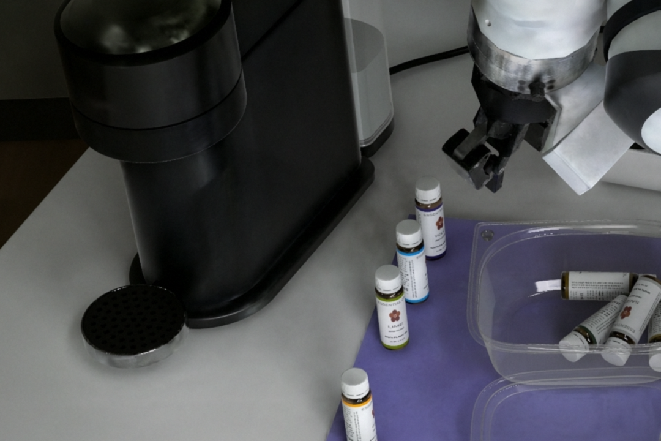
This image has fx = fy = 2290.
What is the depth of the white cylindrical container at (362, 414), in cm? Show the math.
Actual size ~ 2.3 cm
Edge pixels: (344, 417), (373, 413)
Size in pixels = sqrt((373 - 344)**2 + (417 - 413)**2) = 29 px
Depth = focal length * actual size / size in pixels = 2290 * 2.3 / 29 = 181.6 cm
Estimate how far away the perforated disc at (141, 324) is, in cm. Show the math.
Actual size ~ 8.9 cm
Edge pixels: (82, 336), (187, 315)
Size in pixels = sqrt((187 - 82)**2 + (336 - 315)**2) = 107 px
Depth = focal length * actual size / size in pixels = 2290 * 8.9 / 107 = 190.5 cm
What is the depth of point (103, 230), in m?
2.074
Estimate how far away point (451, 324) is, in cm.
192.1
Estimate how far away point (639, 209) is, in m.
2.008
